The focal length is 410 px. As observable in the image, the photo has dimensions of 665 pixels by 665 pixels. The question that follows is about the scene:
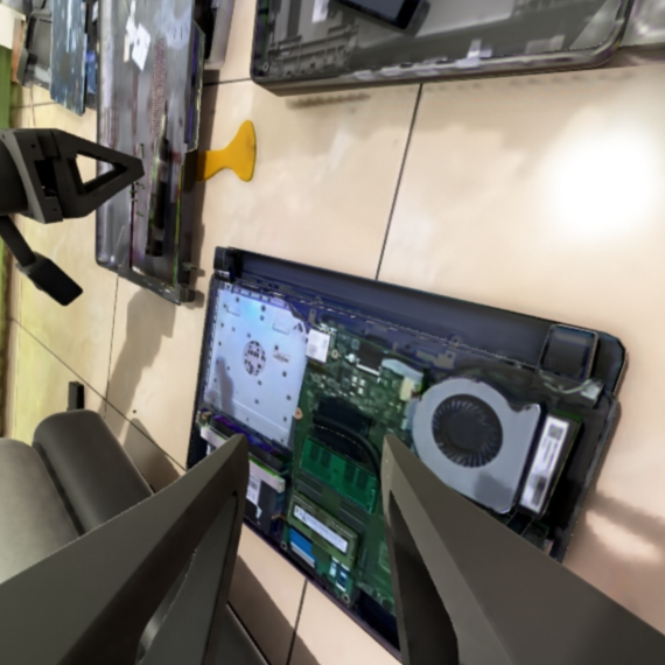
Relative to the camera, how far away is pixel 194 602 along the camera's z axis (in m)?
0.085

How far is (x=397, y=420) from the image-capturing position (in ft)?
0.845

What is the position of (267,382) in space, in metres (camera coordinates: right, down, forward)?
(-0.054, 0.043, 0.348)

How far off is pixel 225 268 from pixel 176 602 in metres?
0.308

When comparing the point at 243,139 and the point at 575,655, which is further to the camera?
the point at 243,139

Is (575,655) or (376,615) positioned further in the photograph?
(376,615)

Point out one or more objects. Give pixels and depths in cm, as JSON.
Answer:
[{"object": "memory stick", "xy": [310, 524], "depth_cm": 30.0}, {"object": "blue motherboard", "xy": [75, 12], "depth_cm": 56.2}]

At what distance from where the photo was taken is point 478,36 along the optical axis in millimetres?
222

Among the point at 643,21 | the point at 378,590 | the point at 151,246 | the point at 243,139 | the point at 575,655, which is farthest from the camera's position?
the point at 151,246

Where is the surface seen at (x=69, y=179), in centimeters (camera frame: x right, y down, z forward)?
(-21.3, -12.4, 34.5)

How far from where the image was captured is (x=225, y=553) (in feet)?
0.302

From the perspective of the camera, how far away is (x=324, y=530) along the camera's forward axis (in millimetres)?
291

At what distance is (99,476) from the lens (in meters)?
0.397

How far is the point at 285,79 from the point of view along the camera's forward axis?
0.963 ft

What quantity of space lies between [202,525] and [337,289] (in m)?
0.238

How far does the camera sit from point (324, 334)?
0.294 m

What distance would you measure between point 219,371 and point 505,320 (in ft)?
0.876

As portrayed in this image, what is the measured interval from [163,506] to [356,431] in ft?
0.700
